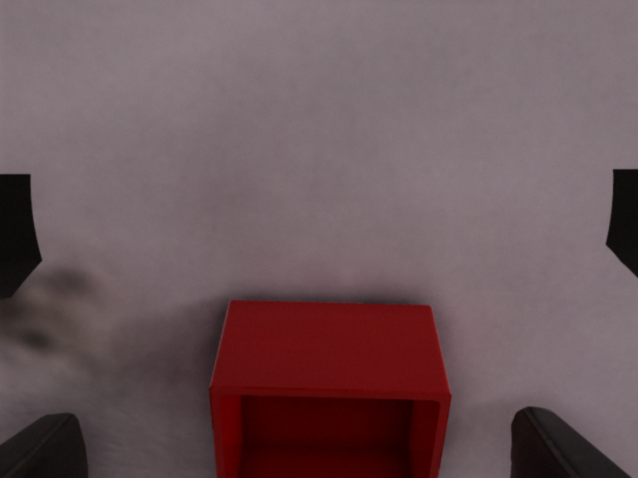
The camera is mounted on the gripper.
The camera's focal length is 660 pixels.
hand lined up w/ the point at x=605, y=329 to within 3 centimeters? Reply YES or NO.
NO
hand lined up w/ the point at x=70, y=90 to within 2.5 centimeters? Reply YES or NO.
NO
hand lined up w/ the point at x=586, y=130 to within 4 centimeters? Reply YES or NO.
NO
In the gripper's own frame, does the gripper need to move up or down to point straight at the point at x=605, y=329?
up
